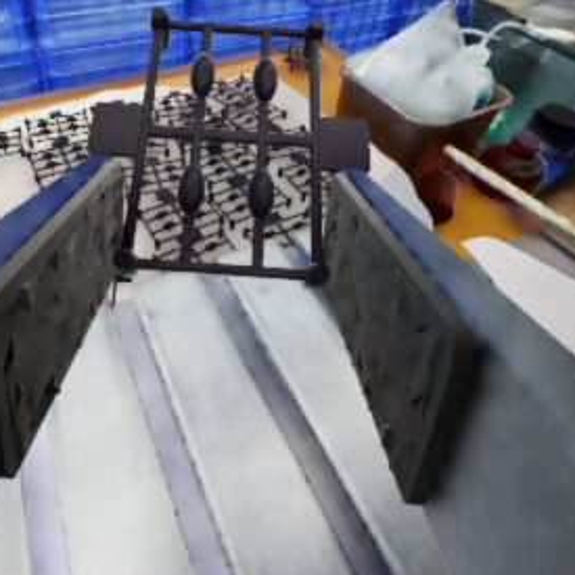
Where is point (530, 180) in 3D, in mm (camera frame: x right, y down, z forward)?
(261, -135, 525)

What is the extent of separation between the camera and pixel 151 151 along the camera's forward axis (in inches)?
16.31

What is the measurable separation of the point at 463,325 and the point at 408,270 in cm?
1.0

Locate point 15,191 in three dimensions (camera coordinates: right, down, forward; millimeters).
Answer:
(-251, -93, 357)

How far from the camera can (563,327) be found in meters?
0.26

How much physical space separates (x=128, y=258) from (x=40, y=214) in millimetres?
29

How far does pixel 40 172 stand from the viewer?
0.38 metres

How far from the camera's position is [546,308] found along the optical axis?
0.27 m

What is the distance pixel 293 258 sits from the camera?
18.7cm

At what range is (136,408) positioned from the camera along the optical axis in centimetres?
13.1

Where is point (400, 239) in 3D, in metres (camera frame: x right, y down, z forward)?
(0.014, -0.008, 0.060)

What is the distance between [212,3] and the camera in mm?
1235

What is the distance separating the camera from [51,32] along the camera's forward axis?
103.5 centimetres

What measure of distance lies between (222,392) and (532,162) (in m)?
0.51

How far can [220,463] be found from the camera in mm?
128
